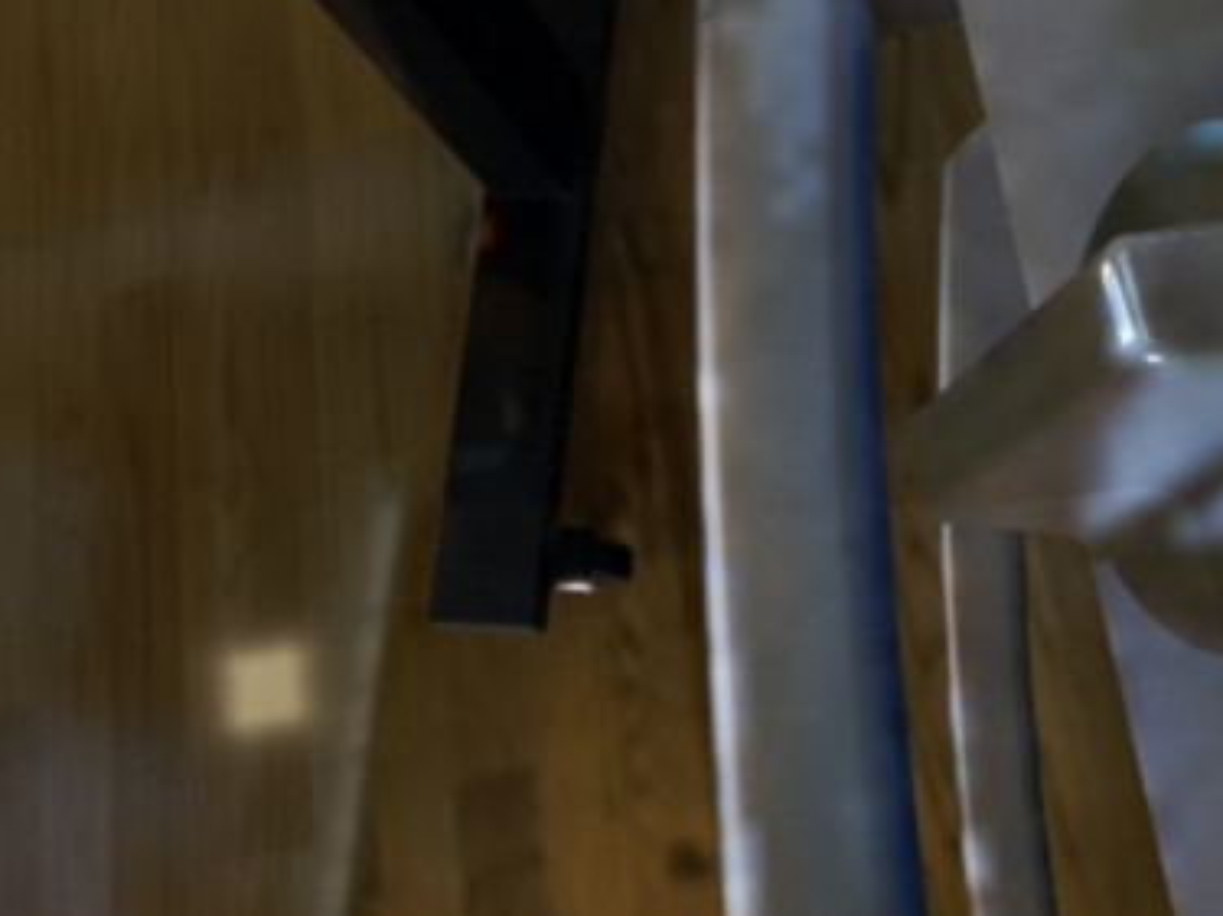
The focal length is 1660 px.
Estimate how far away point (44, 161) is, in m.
1.34
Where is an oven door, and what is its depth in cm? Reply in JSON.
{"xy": [989, 601], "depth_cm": 49.6}
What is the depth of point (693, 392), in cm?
113.1
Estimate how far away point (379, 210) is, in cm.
124.4
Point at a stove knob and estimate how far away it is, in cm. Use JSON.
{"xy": [1178, 418], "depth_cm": 12.2}
